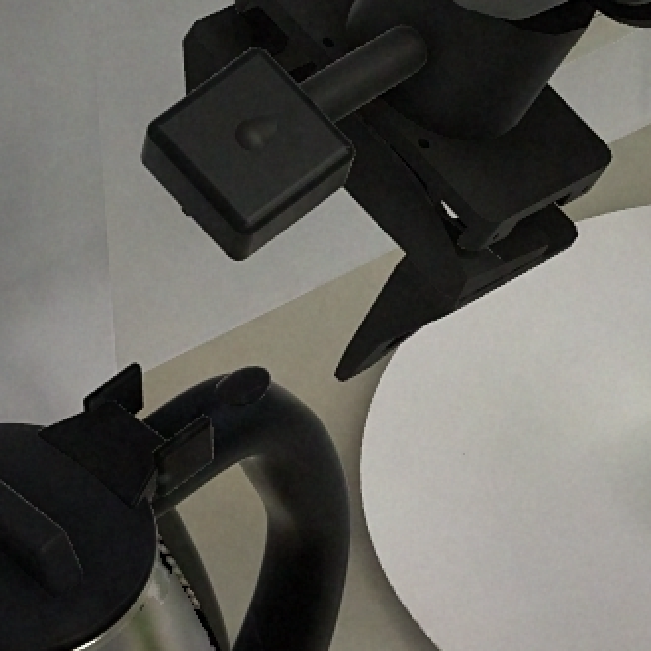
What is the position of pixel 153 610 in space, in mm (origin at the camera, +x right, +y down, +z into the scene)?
(-52, 86, 1364)

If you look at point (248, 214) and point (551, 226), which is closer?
point (248, 214)

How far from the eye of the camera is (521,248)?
4.205 feet

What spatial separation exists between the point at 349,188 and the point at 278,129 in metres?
0.07

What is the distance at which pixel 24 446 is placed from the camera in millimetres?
1383

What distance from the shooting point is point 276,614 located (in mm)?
1512

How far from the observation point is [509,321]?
1.72 metres

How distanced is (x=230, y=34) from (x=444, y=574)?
386 mm

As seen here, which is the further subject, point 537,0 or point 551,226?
point 551,226

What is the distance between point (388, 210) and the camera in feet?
4.15

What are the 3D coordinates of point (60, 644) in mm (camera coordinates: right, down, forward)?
(-78, 94, 1335)

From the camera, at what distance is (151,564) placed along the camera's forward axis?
1.36m

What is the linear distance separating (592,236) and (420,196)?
489mm

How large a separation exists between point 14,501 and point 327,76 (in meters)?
0.20

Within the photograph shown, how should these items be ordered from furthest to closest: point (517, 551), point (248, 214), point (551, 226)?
point (517, 551)
point (551, 226)
point (248, 214)

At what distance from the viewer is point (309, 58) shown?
1.26 metres

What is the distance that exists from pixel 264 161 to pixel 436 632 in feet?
1.43

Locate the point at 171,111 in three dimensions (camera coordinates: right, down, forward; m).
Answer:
(-0.041, -0.057, 1.205)

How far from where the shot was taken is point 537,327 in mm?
1717

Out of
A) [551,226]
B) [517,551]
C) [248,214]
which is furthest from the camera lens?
[517,551]

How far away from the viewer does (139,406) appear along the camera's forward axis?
4.620 feet
